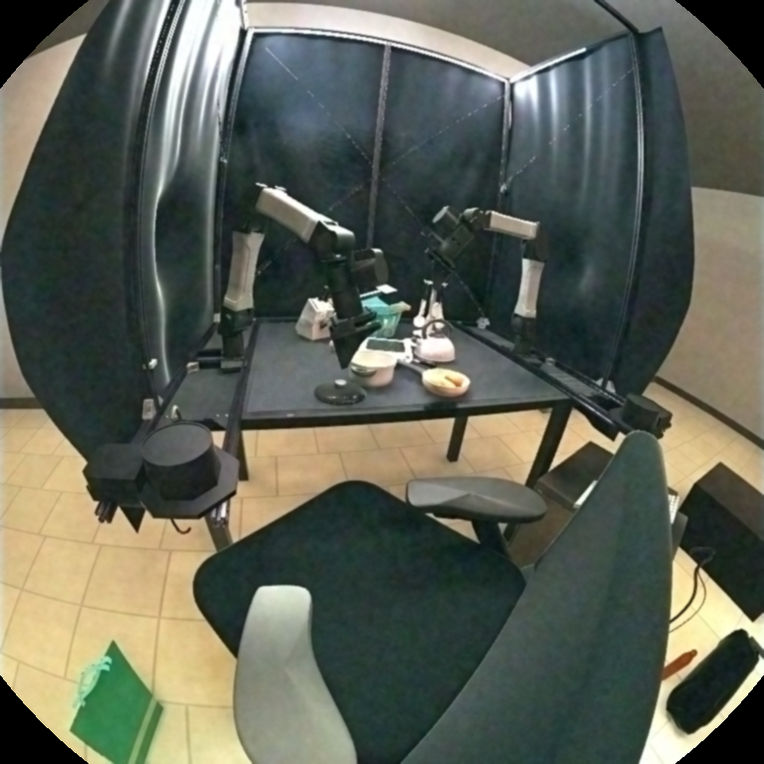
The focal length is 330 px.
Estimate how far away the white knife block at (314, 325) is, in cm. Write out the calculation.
Actual size ≈ 13.1 cm
Edges: (309, 338), (325, 302)
Size in pixels = √((325 - 309)² + (338 - 302)²) = 39 px
Depth = focal length · actual size / size in pixels = 330 · 13.1 / 39 = 110.8 cm
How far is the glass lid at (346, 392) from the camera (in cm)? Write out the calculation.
Actual size ≈ 11.2 cm
Edges: (314, 392), (365, 392)
Size in pixels = 365 - 314 = 51 px
Depth = focal length · actual size / size in pixels = 330 · 11.2 / 51 = 72.5 cm
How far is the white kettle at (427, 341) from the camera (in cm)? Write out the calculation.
Actual size ≈ 11.8 cm
Edges: (411, 341), (450, 341)
Size in pixels = 450 - 411 = 39 px
Depth = focal length · actual size / size in pixels = 330 · 11.8 / 39 = 99.8 cm
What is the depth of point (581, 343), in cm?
102.7
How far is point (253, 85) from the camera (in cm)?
84.6
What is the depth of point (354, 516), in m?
0.674
